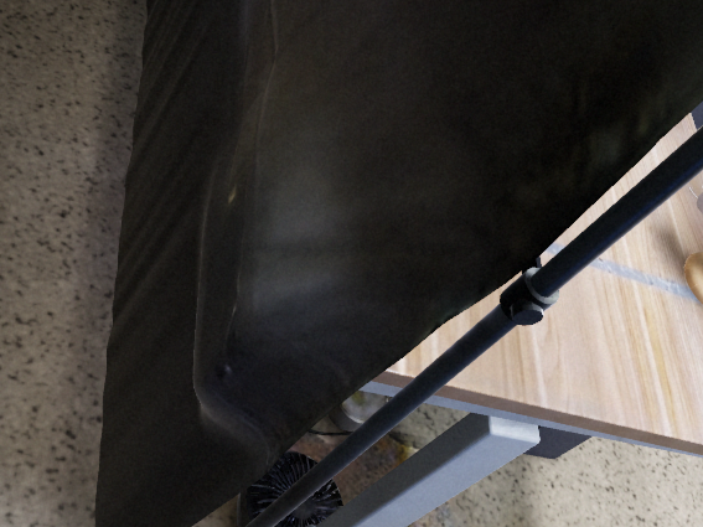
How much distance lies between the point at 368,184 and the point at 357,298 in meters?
0.091

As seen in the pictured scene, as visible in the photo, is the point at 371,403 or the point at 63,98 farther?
the point at 63,98

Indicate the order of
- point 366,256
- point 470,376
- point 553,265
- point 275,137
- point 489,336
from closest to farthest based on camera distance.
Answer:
point 553,265, point 489,336, point 366,256, point 275,137, point 470,376

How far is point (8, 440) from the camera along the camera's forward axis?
61.33 inches

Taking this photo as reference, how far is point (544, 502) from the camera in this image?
2030 mm

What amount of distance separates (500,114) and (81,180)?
1420 millimetres

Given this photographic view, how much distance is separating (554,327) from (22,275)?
1091mm

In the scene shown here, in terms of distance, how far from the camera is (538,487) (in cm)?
204.4

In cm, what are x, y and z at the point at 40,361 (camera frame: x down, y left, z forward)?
(17.3, 54.6, 165.8)

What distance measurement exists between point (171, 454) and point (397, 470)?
28.5cm

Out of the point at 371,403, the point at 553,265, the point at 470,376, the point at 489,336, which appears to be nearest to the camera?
the point at 553,265

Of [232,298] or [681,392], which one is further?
[681,392]

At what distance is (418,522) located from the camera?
6.061 feet

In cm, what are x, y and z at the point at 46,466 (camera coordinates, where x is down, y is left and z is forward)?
(33.8, 50.7, 156.4)

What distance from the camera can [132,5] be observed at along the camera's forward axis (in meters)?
2.244

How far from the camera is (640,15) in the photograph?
519 mm

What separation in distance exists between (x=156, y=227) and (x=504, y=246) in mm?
708

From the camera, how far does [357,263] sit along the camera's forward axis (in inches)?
28.01

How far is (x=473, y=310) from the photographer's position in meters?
0.973

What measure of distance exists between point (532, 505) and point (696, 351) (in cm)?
98.3

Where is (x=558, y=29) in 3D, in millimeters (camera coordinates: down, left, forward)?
(-152, -134, 603)

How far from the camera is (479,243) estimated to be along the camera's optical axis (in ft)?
2.069

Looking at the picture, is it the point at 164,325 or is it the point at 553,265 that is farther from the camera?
the point at 164,325
